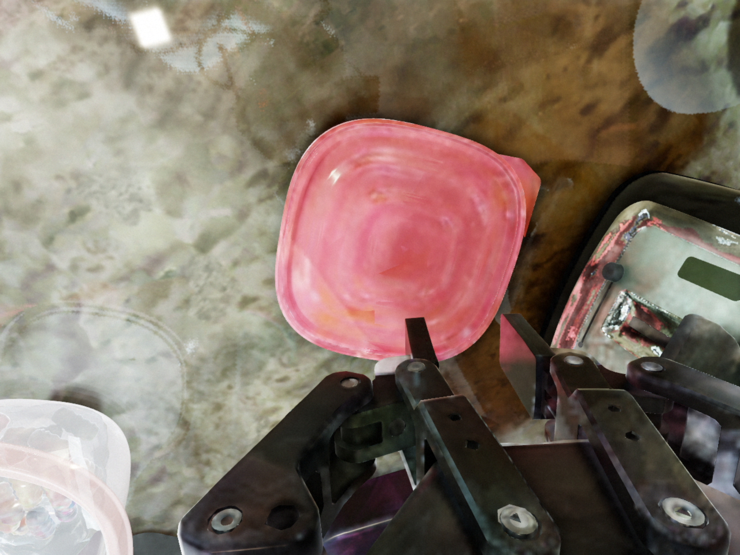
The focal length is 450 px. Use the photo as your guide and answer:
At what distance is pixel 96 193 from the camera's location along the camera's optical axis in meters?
0.263

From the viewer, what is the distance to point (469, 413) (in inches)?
3.69

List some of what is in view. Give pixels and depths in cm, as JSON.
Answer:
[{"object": "red square lid", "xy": [344, 258], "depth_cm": 28.7}]

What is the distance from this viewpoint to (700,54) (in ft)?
0.919

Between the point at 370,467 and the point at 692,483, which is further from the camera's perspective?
the point at 370,467

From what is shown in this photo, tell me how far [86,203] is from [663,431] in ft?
0.976

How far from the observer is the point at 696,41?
0.277m

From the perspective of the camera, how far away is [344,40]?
0.824 feet

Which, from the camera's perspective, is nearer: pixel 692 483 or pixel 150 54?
pixel 692 483

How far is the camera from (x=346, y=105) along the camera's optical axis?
26.3 centimetres

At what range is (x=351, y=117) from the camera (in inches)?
10.48

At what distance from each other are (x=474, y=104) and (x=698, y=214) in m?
0.137

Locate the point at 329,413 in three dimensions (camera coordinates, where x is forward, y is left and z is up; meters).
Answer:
(0.104, 0.009, -0.031)

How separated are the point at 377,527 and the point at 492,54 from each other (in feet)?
1.085

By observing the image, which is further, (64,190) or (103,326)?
(103,326)

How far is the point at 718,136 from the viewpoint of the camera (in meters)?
0.301

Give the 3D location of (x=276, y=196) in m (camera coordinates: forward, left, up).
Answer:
(0.277, 0.058, 0.050)

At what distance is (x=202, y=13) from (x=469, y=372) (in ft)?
0.954
